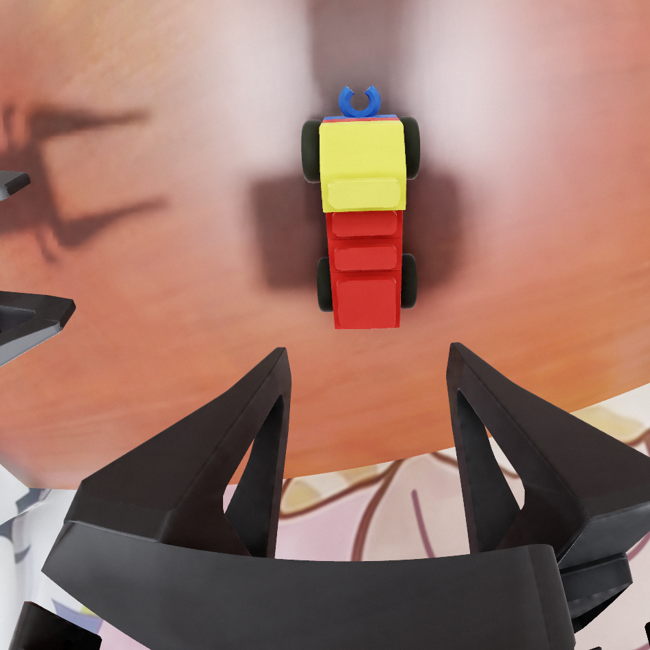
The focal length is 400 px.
Question: How far does the camera sit from point [104, 395] in centimeters? Round it. Return JSON.
Answer: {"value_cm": 30}

Question: From where the camera sits, does point [421, 123] lie nearer than point [61, 273]? Return JSON.
Answer: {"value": true}

Question: what is distance between point [104, 395] and point [421, 123]
Measure in centimeters. Round it. Return JSON.
Answer: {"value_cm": 31}

Question: What is the distance between the camera and point [544, 298] in centimeters? Round it. Return JSON.
Answer: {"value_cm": 22}

Question: Please tell me the depth of point [630, 334] as seen from the camera. Measure in centimeters. Round it. Return JSON.
Answer: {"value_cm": 23}

Question: How far from the camera would you say point [237, 281] is in centimeters? Round it. Return JSON.
Answer: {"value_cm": 22}

